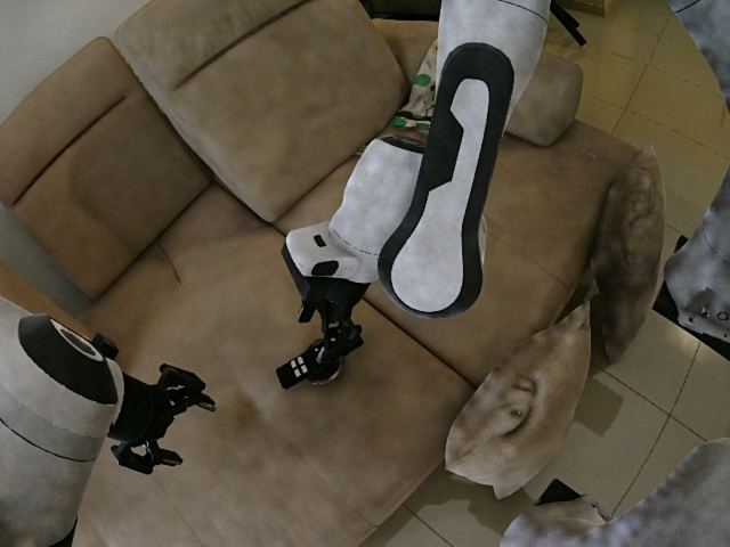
A string stretched from the surface at (681, 467) to the beige pillow located at (541, 405) would measure 0.268 metres.
Of the surface at (681, 467) and the surface at (630, 109), the lower depth value goes to the surface at (681, 467).
From the viewpoint of this photo, the surface at (81, 3) is 0.668 metres away.
Of the two, the surface at (473, 275) and the beige pillow located at (541, 405), the one nearest the camera is the surface at (473, 275).
The depth at the surface at (397, 78) is 0.940 metres.
In the real scene, the surface at (81, 3) and the surface at (397, 78) are separated by 1.021 metres, point to point.
